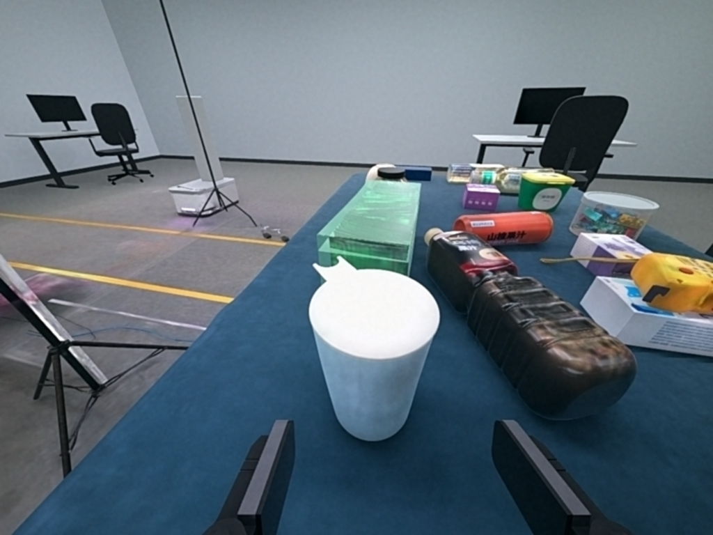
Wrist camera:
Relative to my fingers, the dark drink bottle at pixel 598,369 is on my right.
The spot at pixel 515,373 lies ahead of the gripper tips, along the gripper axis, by 9 cm.
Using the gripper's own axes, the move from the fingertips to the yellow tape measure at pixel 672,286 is 27 cm to the right, 3 cm up and 13 cm forward.
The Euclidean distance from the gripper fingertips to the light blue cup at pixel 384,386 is 3 cm.
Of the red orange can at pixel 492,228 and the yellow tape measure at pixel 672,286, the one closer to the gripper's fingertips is the yellow tape measure.
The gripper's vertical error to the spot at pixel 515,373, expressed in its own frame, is 3 cm down.
